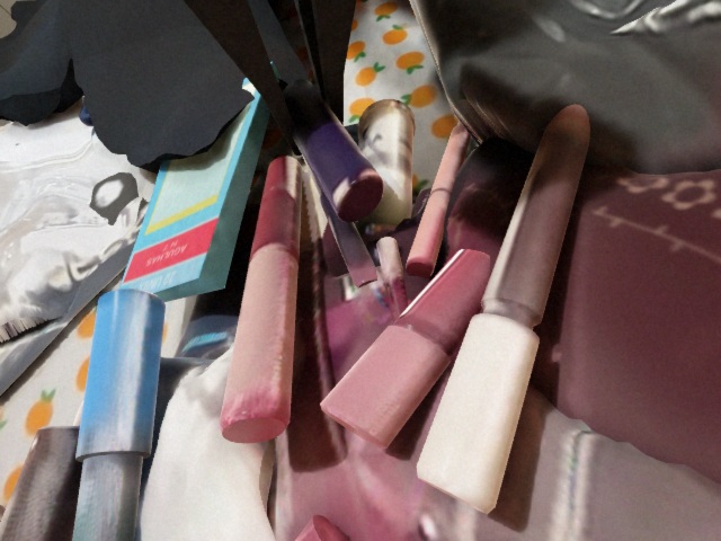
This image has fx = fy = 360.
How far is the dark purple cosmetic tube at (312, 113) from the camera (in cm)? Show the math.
Real size: about 1.9 cm
Edges: (291, 129), (326, 103)
Size in pixels = sqrt((326 - 291)^2 + (129 - 103)^2) = 44 px
Distance = focal length * real size / size in pixels = 360 * 1.9 / 44 = 15.5 cm
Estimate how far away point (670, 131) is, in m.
0.100
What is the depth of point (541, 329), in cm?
8.7
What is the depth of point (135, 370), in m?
0.100
